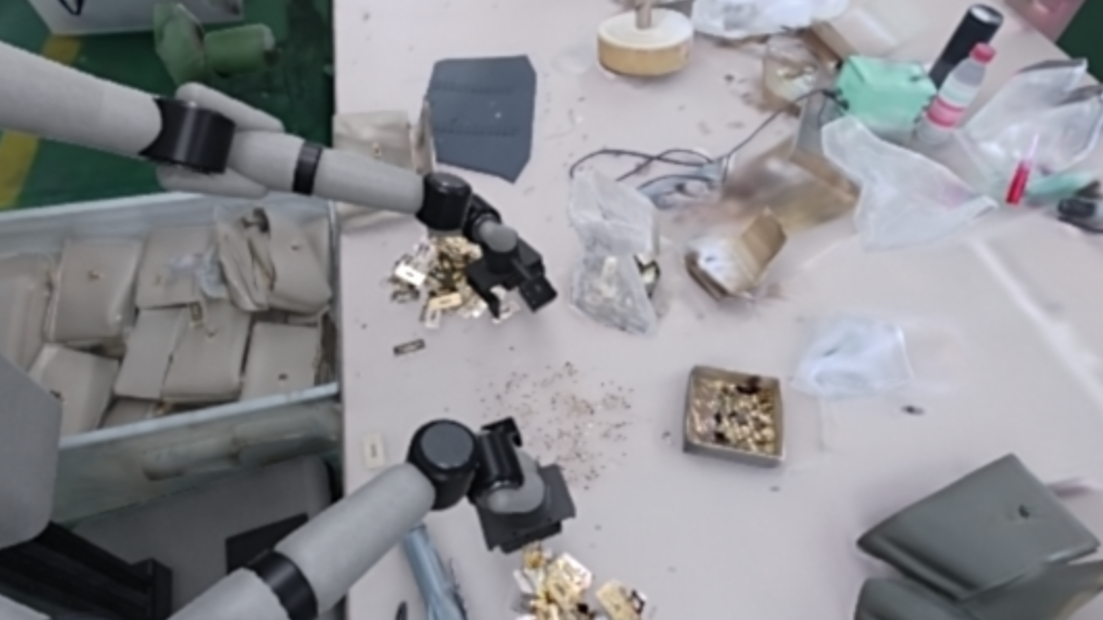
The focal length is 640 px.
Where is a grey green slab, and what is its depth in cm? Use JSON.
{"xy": [985, 544], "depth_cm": 77.1}
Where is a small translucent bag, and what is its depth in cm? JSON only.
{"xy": [845, 358], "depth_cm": 99.8}
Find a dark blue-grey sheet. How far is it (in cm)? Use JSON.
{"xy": [477, 121], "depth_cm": 129.2}
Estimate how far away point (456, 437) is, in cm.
57.8
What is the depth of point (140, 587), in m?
1.106
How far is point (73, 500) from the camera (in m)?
1.327
